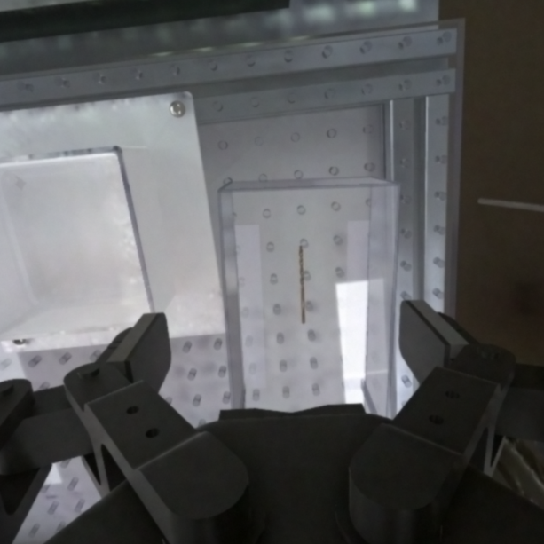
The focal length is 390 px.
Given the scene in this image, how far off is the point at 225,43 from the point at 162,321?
0.796ft

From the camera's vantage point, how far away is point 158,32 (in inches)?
11.44

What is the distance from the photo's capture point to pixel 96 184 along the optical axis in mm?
269

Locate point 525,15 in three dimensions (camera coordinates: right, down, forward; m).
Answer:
(0.589, -0.596, 0.912)

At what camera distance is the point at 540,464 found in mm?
1001

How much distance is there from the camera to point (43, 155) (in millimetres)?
215

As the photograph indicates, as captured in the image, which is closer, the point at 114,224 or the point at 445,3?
the point at 114,224

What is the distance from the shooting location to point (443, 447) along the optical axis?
62 mm

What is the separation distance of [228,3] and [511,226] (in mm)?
1053

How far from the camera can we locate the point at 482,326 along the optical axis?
1.14 m

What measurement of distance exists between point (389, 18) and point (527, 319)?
43.98 inches

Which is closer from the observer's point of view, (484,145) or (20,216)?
(20,216)

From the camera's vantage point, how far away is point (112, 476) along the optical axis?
0.268 feet

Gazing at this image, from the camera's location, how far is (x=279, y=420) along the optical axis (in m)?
0.08

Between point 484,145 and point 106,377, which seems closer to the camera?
point 106,377

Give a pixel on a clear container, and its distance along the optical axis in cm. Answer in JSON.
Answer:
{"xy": [345, 277], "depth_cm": 29.1}

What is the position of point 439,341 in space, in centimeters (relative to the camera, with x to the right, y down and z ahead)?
(4.7, 1.9, 11.0)
